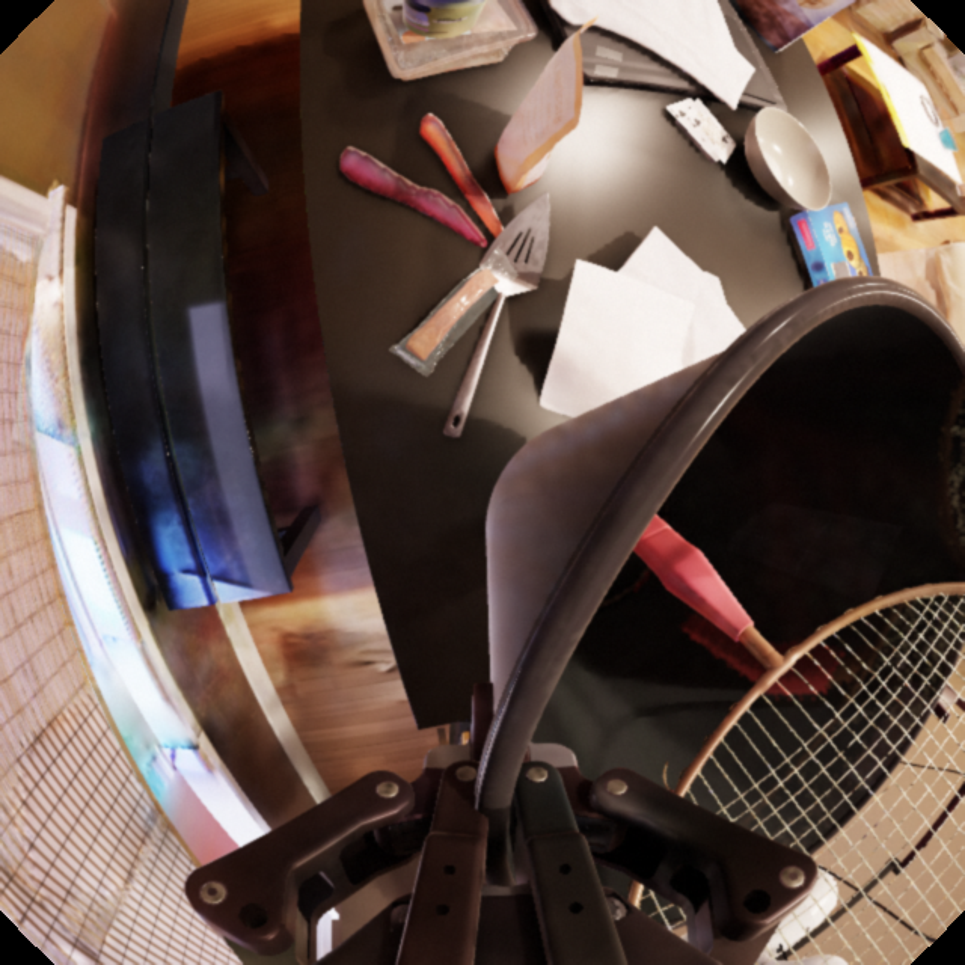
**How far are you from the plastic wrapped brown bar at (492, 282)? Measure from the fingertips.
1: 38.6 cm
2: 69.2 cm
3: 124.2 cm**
1: 38.6 cm

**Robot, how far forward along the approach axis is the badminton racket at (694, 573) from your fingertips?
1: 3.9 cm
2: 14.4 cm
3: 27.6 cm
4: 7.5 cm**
4: 7.5 cm

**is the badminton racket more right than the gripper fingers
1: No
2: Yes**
2: Yes

